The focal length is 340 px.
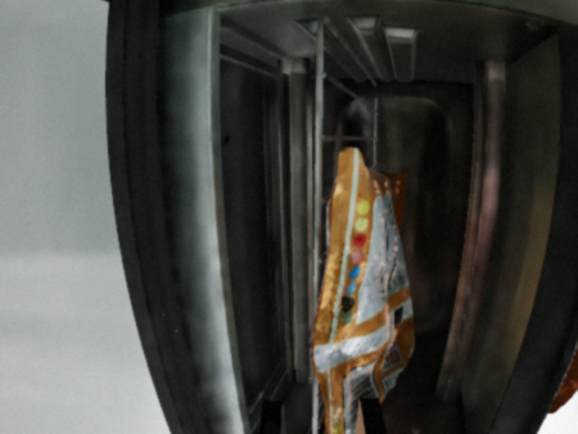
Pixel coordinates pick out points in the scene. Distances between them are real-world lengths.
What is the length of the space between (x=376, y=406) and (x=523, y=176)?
141mm

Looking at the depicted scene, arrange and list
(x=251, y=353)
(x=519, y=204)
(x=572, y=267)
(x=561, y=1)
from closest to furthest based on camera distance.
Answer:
(x=561, y=1), (x=572, y=267), (x=519, y=204), (x=251, y=353)

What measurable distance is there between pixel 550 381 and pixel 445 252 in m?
0.19

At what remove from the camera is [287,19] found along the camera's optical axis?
0.444 ft

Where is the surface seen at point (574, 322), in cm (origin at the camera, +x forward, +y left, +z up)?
(11.0, -12.7, -4.4)

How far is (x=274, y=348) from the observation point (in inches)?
10.67

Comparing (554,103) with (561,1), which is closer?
(561,1)

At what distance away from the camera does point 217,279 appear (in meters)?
0.14

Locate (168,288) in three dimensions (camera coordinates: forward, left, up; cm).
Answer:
(13.3, 5.0, -2.8)

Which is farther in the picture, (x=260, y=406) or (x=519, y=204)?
(x=260, y=406)

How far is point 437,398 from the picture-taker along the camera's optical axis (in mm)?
229

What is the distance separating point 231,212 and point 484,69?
175 mm

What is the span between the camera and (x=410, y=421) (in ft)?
0.69

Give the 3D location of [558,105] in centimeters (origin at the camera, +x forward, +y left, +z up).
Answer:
(10.7, -11.1, 5.0)

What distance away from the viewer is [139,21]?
0.10 m

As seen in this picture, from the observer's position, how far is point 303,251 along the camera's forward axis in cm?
23.6

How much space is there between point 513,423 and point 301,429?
5.79 inches

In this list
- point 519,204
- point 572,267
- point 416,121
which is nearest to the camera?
point 572,267

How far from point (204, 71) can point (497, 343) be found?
0.21 metres

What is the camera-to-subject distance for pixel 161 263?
0.13 m

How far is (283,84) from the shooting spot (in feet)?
0.72

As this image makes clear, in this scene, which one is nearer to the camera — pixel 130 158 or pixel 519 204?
pixel 130 158

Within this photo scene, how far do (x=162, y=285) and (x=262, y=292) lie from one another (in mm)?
123
